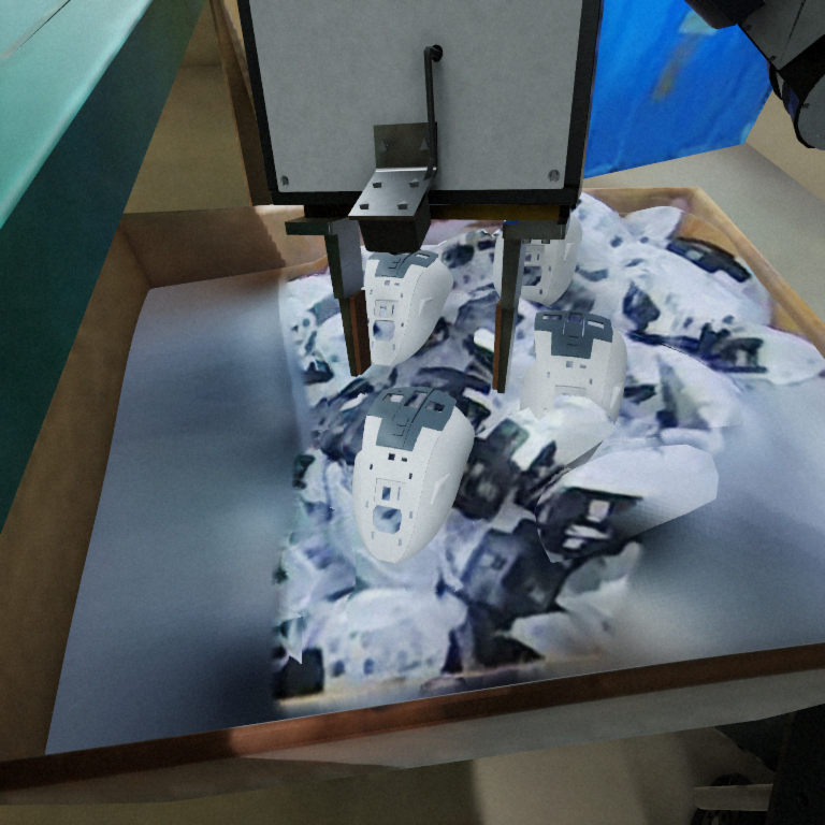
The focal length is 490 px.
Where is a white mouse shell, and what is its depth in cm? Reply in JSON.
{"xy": [437, 475], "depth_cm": 28.2}
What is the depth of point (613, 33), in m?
0.702
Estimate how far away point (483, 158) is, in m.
0.197
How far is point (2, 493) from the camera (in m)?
0.144
